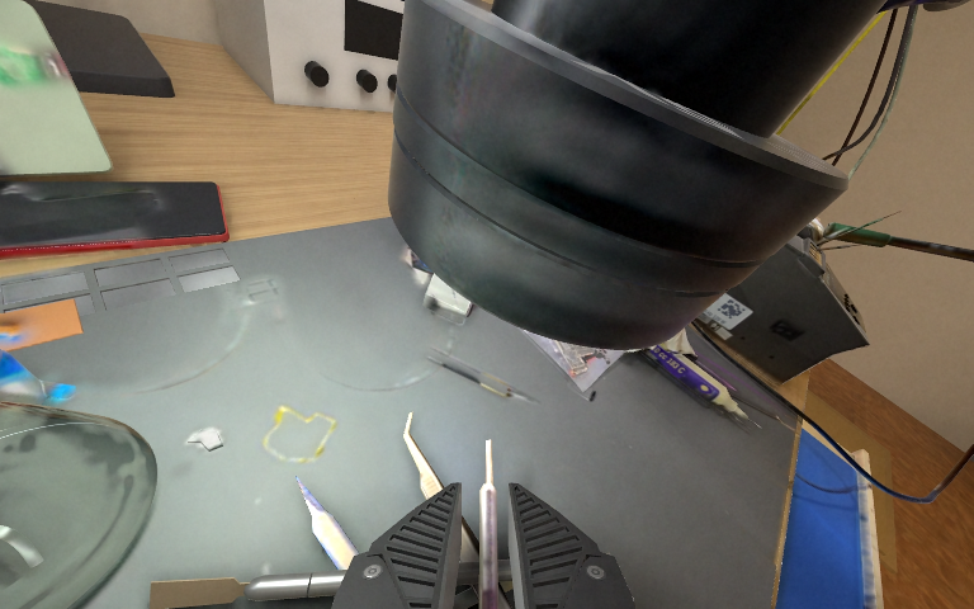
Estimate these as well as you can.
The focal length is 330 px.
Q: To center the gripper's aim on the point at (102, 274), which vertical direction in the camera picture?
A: Up
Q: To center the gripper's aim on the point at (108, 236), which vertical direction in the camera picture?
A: Up
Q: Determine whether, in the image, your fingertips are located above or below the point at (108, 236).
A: Below
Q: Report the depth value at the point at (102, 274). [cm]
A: About 19.8 centimeters
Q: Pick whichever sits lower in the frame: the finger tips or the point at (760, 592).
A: The point at (760, 592)
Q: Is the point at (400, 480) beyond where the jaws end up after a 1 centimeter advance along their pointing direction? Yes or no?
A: Yes
